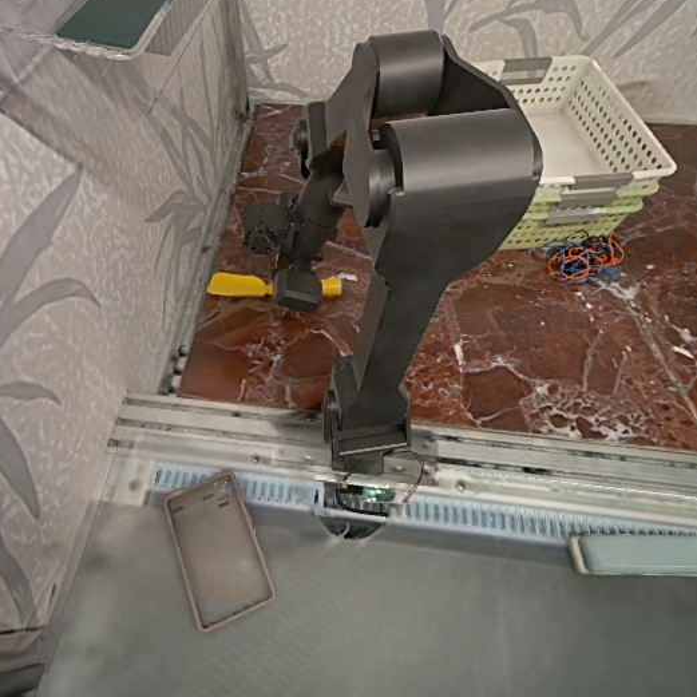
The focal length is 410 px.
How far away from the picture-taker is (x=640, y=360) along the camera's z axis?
645 millimetres

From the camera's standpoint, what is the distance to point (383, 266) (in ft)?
0.753

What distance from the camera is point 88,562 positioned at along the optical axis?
411mm

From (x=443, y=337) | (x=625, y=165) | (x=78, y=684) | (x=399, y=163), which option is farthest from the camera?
(x=625, y=165)

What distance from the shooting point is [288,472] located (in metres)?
0.494

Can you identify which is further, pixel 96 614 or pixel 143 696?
pixel 96 614

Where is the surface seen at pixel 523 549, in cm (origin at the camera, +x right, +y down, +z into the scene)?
(19.2, 23.1, 48.6)

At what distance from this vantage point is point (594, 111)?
763 mm

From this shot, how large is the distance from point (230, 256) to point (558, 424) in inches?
21.28

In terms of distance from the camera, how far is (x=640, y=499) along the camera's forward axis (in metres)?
0.534

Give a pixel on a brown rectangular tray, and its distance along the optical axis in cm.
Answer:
[202, 535], 44.0 cm

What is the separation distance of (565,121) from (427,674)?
88.6 centimetres

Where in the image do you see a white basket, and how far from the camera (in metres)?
(565, 141), 0.792 metres

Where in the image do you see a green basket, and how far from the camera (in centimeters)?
[604,197], 64.2 centimeters

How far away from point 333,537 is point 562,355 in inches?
16.31

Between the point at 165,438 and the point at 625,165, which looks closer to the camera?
the point at 165,438

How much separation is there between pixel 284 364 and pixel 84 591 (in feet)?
1.187

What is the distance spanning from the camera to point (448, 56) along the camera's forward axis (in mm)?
241

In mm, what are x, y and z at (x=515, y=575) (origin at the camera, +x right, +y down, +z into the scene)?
(178, 254, 469)

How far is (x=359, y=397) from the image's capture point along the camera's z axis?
0.383 metres
